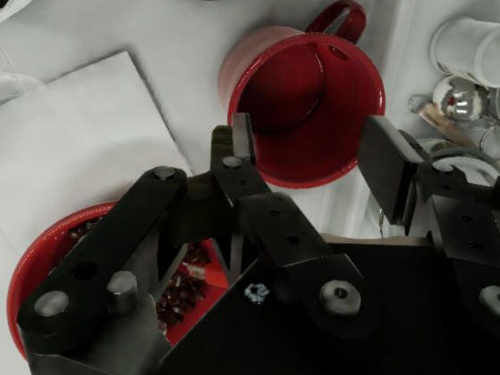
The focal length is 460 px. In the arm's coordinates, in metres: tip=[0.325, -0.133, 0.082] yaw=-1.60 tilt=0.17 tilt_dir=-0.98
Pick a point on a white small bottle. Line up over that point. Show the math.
White small bottle: at (476, 60)
Going straight down, the gripper lands at: (232, 62)
Gap right in the image ≈ 0.150 m
Gap up in the image ≈ 0.009 m
Image right, in the arm's axes = (cos(yaw), sin(yaw)) = (cos(-1.60), sin(-1.60)) = (-0.029, -1.000)
Image up, in the arm's axes = (-sin(yaw), cos(yaw)) = (1.000, -0.029)
Move = gap right × image right + gap up × image up = 0.150 × (-0.029, -1.000) + 0.009 × (1.000, -0.029) = (0.005, -0.150) m
Goal = tip + move = (0.325, -0.133) + (0.005, -0.150) = (0.330, -0.283) m
Distance to move = √(0.005² + (-0.150)²) = 0.150 m
Lined up to begin with (within 0.02 m)? 0.150 ≥ 0.02, so no
